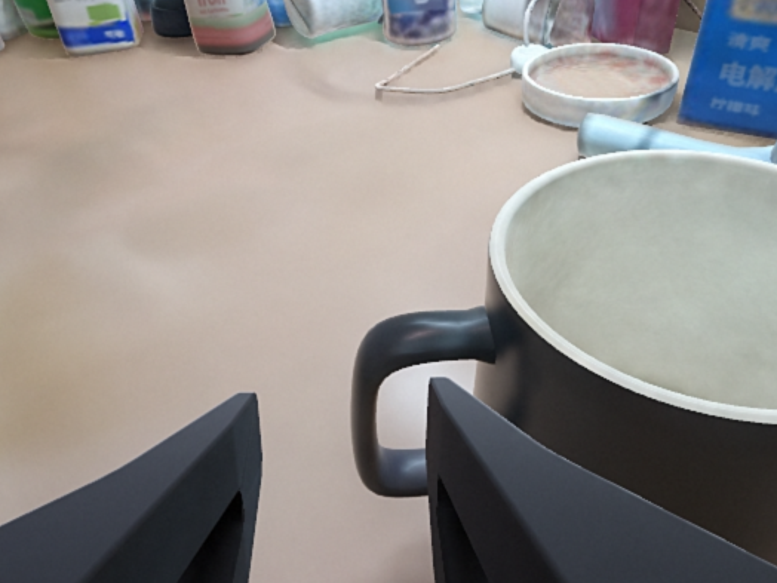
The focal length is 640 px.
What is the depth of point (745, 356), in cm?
18.5
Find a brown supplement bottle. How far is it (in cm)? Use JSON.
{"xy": [243, 22], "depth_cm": 52.2}
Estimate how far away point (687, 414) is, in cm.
10.2
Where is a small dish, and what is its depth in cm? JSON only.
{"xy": [607, 76], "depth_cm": 42.0}
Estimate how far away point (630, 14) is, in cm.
44.5
